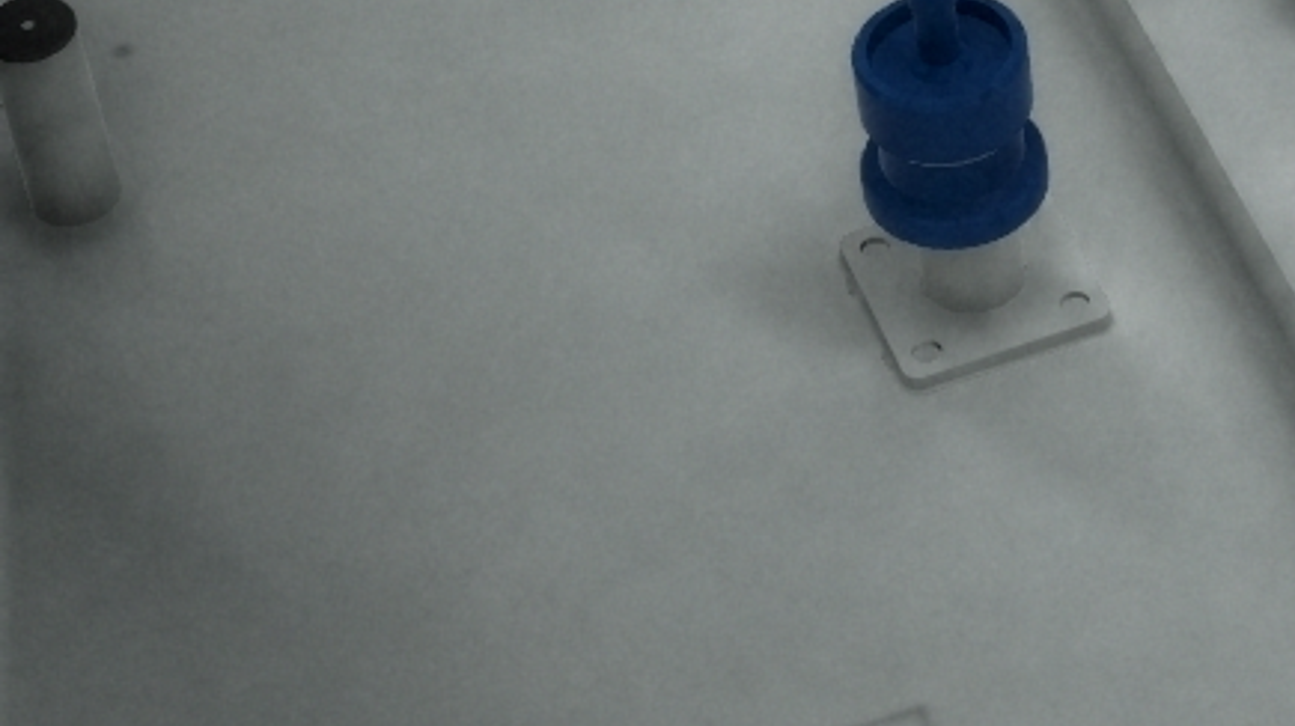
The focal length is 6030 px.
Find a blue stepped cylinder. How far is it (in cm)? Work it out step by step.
Pixel: (971, 72)
Edge pixels: (860, 113), (1032, 100)
Size in the image = sqrt((1032 - 860)**2 + (113 - 100)**2) = 172 px
Physical size ~ 1.3 cm
Depth = focal length * physical size / size in the image = 6030 * 1.3 / 172 = 45.6 cm
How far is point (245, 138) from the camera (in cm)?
49.8
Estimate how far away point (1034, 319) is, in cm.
47.3
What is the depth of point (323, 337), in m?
0.481
